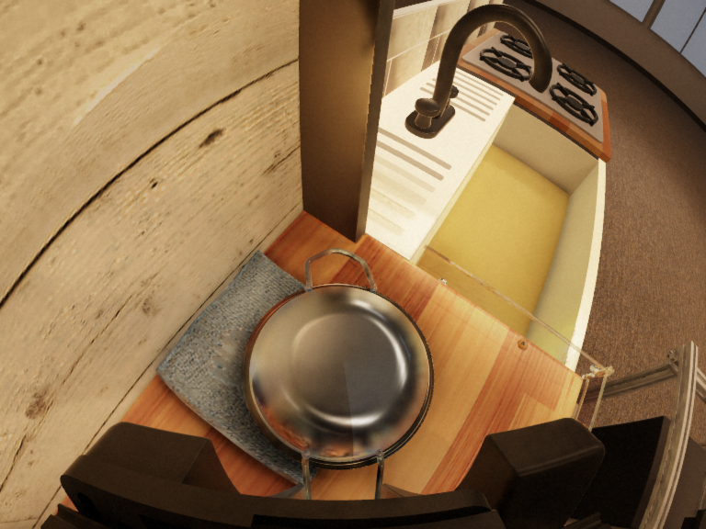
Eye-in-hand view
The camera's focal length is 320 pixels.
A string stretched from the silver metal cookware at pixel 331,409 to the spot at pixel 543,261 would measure 13.5 in.
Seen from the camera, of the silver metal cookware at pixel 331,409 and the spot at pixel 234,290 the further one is the spot at pixel 234,290.
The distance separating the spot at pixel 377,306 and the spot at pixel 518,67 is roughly 19.4 in.
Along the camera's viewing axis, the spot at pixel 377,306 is 5.8 in out.
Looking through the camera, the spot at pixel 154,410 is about 6.0 in away.
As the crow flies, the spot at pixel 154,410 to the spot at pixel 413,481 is 6.1 in.
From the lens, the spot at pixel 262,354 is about 5.3 in away.
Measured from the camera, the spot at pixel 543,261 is 13.8 in away.
